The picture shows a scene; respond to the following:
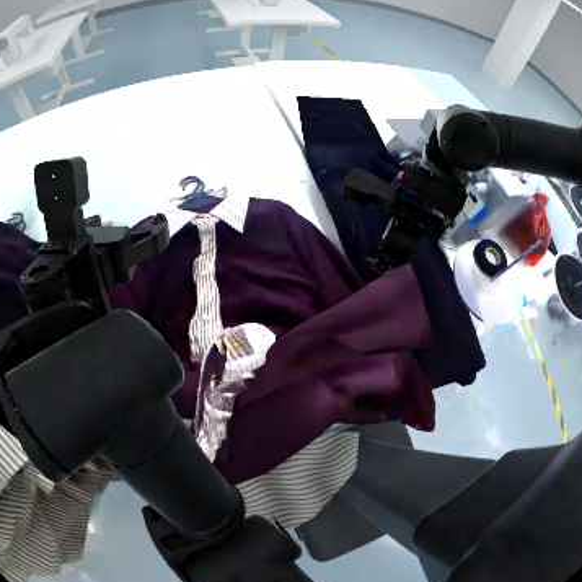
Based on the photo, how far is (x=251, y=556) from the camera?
21.5 centimetres

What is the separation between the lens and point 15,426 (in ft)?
0.32

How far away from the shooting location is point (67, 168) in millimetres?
183

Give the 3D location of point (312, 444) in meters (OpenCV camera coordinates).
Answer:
(0.037, 0.270, 0.473)

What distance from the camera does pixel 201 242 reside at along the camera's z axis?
0.56 metres

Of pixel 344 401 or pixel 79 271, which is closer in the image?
pixel 79 271

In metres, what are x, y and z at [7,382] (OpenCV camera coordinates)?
(-0.163, 0.060, 0.110)

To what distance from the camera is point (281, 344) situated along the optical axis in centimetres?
47.4

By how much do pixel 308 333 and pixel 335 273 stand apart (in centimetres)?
15.0

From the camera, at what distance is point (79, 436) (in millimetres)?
125

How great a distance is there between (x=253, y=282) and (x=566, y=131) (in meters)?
0.56

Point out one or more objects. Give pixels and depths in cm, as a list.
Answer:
- dark maroon garment (321, 336): 45.8 cm
- dark tape roll (494, 268): 50.7 cm

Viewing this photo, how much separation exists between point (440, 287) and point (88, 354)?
630 millimetres

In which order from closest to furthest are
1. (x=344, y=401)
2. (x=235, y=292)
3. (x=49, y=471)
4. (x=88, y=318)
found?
(x=49, y=471), (x=88, y=318), (x=344, y=401), (x=235, y=292)

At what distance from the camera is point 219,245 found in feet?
1.86

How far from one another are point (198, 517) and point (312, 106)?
97.8 cm

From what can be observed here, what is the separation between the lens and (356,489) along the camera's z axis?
550 millimetres

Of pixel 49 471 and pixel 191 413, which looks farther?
pixel 191 413
